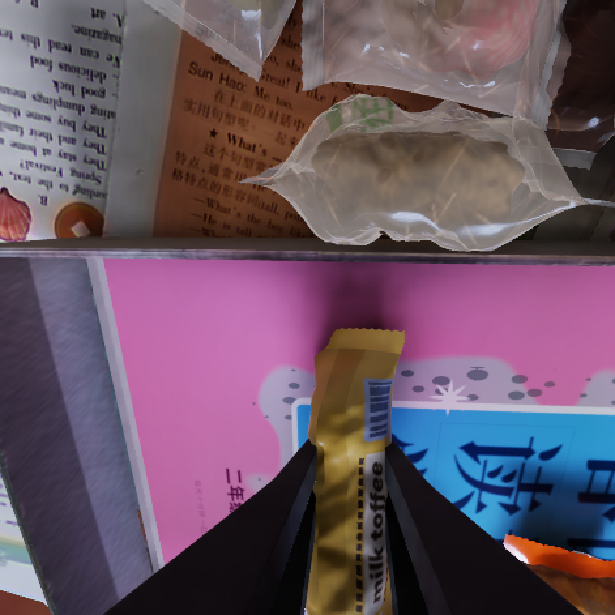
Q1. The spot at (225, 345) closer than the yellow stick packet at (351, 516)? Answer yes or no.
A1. no

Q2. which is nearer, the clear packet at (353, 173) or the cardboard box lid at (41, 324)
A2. the clear packet

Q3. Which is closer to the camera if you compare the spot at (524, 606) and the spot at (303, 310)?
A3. the spot at (524, 606)

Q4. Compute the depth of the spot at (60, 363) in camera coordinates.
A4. approximately 0.115 metres

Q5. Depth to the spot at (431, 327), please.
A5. approximately 0.102 metres

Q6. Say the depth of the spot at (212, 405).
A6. approximately 0.125 metres

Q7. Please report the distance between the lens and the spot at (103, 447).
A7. approximately 0.135 metres

